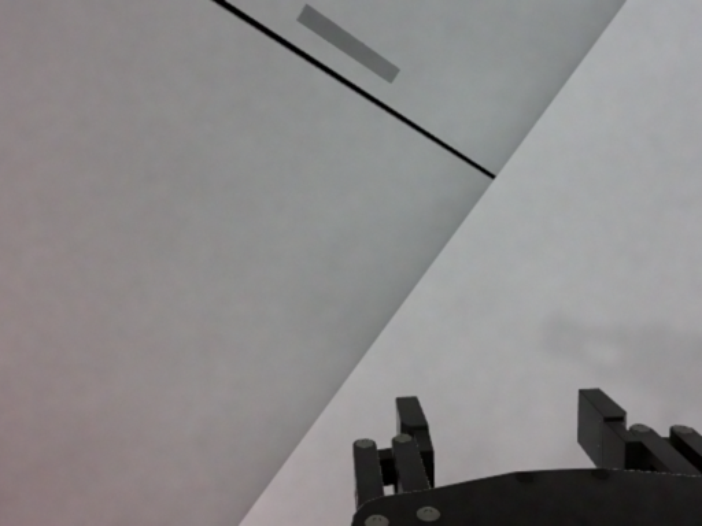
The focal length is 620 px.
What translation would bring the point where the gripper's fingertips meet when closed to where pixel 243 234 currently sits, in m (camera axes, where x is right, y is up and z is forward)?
(-0.098, 0.062, 0.124)

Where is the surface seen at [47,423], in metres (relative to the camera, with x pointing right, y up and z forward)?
(-0.157, -0.083, 0.318)

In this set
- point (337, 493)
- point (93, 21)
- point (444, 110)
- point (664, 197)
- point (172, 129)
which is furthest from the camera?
point (337, 493)

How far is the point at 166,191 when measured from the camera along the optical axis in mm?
274

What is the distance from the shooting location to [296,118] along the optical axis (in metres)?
0.284

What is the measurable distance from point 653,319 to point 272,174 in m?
0.189

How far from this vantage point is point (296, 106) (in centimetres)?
28.0

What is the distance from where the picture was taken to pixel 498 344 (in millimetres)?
336

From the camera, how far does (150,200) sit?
10.75 inches

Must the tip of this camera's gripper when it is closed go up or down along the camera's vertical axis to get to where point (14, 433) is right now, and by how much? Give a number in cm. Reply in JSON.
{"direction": "down", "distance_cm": 3.8}

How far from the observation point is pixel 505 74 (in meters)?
0.327

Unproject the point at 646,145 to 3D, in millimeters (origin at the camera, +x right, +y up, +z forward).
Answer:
(146, 58, 305)

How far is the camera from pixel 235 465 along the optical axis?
16.25 inches

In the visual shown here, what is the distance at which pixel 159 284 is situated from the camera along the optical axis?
0.987ft

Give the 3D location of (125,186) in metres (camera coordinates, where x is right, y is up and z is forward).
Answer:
(-0.097, 0.033, 0.264)

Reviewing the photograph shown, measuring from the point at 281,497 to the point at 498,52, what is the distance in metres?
0.319

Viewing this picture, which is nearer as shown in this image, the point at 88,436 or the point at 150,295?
the point at 150,295

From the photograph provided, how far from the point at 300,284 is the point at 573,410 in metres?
0.156

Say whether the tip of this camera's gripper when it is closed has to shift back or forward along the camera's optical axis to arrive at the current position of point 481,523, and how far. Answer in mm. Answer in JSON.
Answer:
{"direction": "back", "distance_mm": 69}

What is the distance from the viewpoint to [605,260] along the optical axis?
305 millimetres

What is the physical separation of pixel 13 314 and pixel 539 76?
29.1 centimetres

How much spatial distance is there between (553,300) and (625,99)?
0.365 feet

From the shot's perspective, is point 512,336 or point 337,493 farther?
point 337,493

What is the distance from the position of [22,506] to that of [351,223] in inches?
9.52

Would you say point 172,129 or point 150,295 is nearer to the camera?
point 172,129

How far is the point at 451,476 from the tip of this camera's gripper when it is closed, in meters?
0.167

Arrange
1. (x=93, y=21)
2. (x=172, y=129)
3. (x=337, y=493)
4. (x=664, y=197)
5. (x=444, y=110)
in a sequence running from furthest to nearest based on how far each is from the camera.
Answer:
(x=337, y=493) → (x=444, y=110) → (x=664, y=197) → (x=172, y=129) → (x=93, y=21)
